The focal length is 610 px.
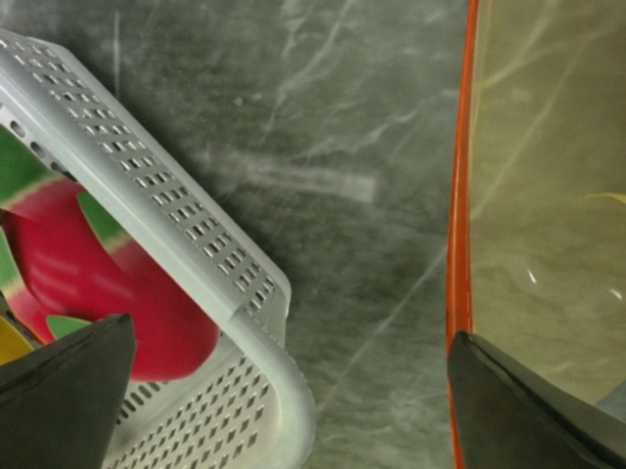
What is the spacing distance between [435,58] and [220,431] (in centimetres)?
20.1

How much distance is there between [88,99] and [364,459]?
25.3cm

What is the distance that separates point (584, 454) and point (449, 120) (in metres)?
0.212

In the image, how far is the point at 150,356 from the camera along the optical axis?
27.7 centimetres

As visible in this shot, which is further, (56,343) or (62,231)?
(62,231)

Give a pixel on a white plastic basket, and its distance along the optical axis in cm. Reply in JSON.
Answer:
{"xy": [106, 170], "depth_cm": 21.0}

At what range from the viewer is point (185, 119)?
1.034 ft

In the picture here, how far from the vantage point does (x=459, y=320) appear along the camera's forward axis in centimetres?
18.0

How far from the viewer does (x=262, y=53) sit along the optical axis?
11.41 inches

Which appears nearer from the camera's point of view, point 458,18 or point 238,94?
point 458,18

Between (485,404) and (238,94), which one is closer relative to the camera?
(485,404)

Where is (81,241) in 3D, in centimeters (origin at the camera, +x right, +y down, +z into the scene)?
(-10.1, 0.3, 26.5)

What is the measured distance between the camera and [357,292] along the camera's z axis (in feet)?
1.056

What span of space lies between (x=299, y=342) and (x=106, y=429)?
0.712 feet

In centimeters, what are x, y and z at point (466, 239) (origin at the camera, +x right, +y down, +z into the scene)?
(4.4, 0.2, 17.4)

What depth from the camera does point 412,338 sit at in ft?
1.057

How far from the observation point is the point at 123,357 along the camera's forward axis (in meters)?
0.140

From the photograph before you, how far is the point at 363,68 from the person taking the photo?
0.278 m
